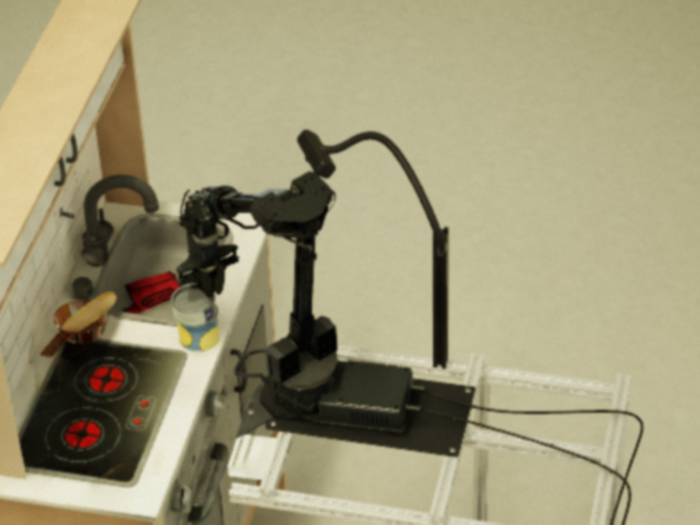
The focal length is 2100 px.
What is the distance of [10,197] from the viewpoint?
2.76 m

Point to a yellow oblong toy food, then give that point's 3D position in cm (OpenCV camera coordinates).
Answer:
[94,312], at (-38.6, 7.6, 316.4)

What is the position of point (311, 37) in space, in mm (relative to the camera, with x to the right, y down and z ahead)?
(-90, -525, 4905)

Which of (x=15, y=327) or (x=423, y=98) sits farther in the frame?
(x=423, y=98)

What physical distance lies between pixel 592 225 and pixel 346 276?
0.53 metres

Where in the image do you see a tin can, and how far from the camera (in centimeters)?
[210,314], 310.6 centimeters

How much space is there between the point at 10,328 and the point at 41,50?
1.333 feet

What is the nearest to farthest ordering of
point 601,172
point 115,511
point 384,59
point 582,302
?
point 115,511 < point 582,302 < point 601,172 < point 384,59

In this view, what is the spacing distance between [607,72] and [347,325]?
1005 mm

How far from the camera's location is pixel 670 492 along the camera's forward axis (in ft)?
12.55

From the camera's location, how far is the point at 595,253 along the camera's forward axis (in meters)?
4.32

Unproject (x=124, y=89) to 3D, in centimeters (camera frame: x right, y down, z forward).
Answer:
(-34.9, -26.8, 325.3)

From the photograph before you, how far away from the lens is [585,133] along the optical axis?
4608mm

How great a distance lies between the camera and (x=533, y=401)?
400.5cm

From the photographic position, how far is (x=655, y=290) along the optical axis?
13.863ft

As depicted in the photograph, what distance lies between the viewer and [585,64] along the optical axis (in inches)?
188.73

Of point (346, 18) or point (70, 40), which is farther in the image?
point (346, 18)

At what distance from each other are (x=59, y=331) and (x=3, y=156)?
40.4cm

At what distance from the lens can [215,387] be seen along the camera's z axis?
125.17 inches
